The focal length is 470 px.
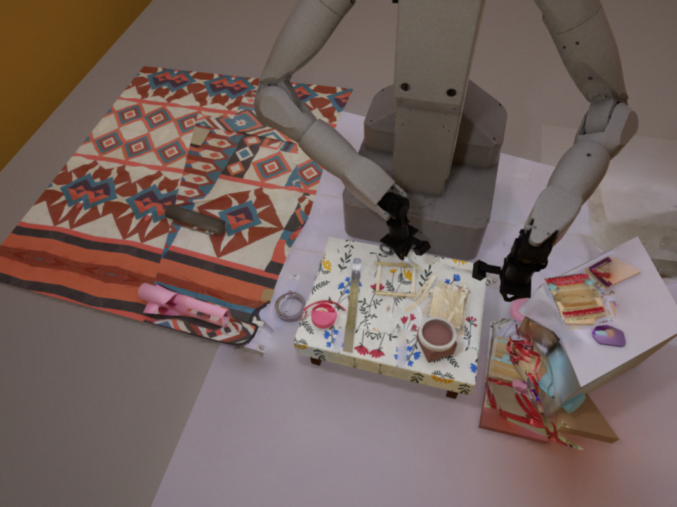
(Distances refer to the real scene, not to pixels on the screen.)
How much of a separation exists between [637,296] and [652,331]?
104mm

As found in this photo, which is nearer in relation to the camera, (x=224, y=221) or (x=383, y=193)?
(x=383, y=193)

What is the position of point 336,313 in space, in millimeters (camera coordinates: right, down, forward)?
(-6, 179, 1422)

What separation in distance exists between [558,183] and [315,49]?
68.2cm

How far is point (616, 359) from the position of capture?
1257mm

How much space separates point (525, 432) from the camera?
1400 mm

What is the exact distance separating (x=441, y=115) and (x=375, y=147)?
0.428 meters

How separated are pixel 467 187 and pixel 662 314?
2.206ft

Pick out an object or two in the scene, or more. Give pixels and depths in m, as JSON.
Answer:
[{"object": "craft board", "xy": [521, 409], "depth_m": 1.439}, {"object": "pink paper roll", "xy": [207, 312], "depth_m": 1.615}, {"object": "craft decoration", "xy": [536, 369], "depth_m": 1.400}, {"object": "big white box", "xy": [648, 325], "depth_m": 1.306}, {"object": "decorated stick board", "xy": [567, 296], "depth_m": 1.352}, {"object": "tape roll", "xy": [298, 317], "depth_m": 1.646}]

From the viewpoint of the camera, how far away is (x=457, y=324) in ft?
4.473

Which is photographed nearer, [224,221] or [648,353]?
[648,353]

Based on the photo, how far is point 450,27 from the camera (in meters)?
1.095

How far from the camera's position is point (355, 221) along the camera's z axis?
5.586 ft

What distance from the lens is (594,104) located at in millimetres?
1222

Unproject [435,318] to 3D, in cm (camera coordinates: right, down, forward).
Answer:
(26.6, 17.9, 131.5)

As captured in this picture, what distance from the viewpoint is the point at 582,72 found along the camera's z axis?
3.828ft

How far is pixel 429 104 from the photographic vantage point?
51.26 inches
